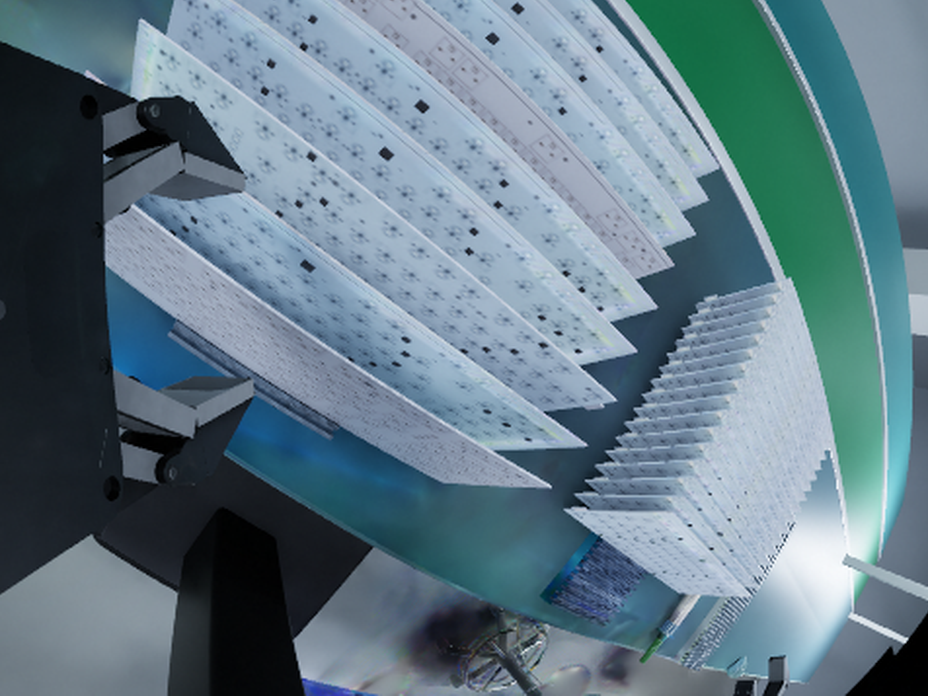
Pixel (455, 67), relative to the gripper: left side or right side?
Right.
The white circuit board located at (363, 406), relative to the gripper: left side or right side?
Right.
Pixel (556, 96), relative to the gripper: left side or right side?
Right.
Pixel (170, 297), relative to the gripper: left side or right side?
Left.
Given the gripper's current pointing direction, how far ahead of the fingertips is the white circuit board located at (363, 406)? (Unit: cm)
11.7 centimeters.
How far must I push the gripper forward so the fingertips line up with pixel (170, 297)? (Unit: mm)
93 millimeters.
